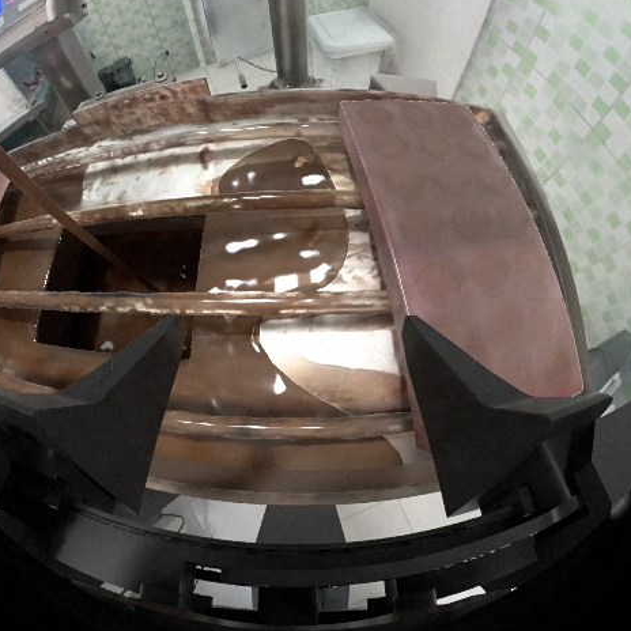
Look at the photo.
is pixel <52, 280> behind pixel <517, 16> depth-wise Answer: No
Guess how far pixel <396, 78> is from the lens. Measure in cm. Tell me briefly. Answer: Approximately 26.5 cm.
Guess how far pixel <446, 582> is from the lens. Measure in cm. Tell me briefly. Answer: Roughly 4.2 cm.
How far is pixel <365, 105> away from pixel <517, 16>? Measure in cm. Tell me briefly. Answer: Somewhere around 102.2 cm.
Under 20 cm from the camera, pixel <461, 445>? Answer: Yes
